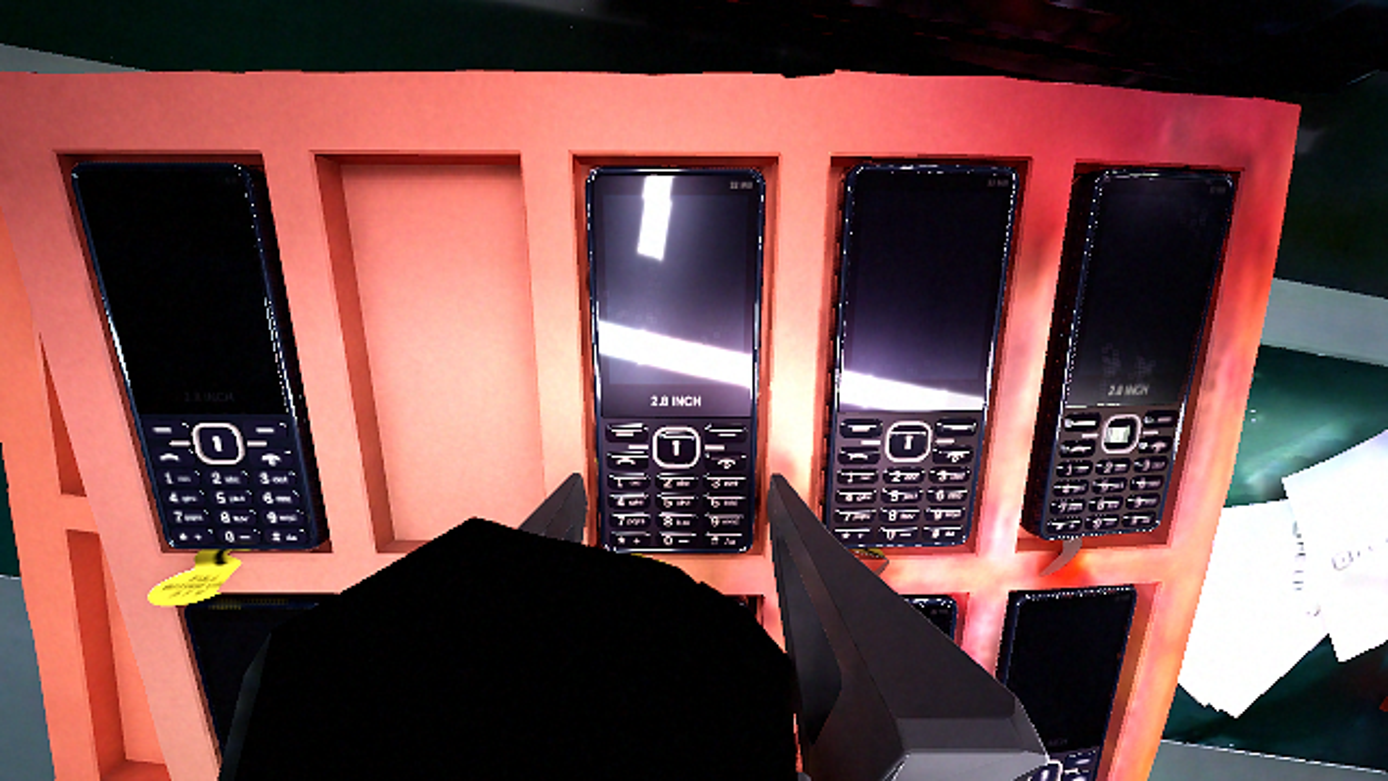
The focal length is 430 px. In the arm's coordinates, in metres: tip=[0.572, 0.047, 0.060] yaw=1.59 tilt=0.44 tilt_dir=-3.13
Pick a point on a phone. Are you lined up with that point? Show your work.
Phone: pixel (697, 244)
Where the gripper would land: (678, 469)
Error right in the image: about 0.005 m
Error up in the image: about 0.073 m
Image right, in the arm's axes = (cos(yaw), sin(yaw)) = (cos(1.59), sin(1.59)) = (-0.019, 1.000)
Image up, in the arm's axes = (-sin(yaw), cos(yaw)) = (-1.000, -0.019)
Move = error right * image right + error up * image up = 0.005 * (-0.019, 1.000) + 0.073 * (-1.000, -0.019) = (-0.073, 0.004) m
Target = tip + move = (0.572, 0.047) + (-0.073, 0.004) = (0.499, 0.051) m
Distance to move = sqrt((-0.073)^2 + 0.004^2) = 0.073 m
Lined up (within 0.02 m)? 0.073 >= 0.02, so no
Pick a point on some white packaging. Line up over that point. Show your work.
White packaging: pixel (1237, 662)
Where the gripper would land: (678, 469)
Error right in the image: about 0.385 m
Error up in the image: about -0.187 m
Image right, in the arm's axes = (cos(yaw), sin(yaw)) = (cos(1.59), sin(1.59)) = (-0.019, 1.000)
Image up, in the arm's axes = (-sin(yaw), cos(yaw)) = (-1.000, -0.019)
Move = error right * image right + error up * image up = 0.385 * (-0.019, 1.000) + (-0.187) * (-1.000, -0.019) = (0.180, 0.389) m
Target = tip + move = (0.572, 0.047) + (0.180, 0.389) = (0.752, 0.436) m
Distance to move = sqrt(0.180^2 + 0.389^2) = 0.429 m
Lined up before the move (within 0.02 m)? 0.429 >= 0.02, so no
